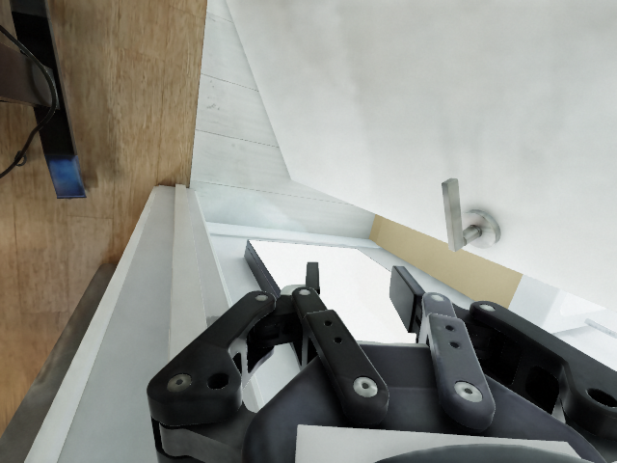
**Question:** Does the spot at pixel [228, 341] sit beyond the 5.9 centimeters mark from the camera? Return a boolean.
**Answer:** true

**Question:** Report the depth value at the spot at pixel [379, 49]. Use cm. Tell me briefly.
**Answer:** The spot at pixel [379, 49] sits about 46.3 centimeters away.

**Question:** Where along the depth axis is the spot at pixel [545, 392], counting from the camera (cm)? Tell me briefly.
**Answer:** It's about 9.8 centimeters away.

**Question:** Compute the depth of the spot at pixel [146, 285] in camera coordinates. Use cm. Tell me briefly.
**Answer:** It's 37.4 centimeters away.

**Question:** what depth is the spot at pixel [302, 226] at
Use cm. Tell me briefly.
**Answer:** Roughly 140.7 centimeters from the viewpoint.

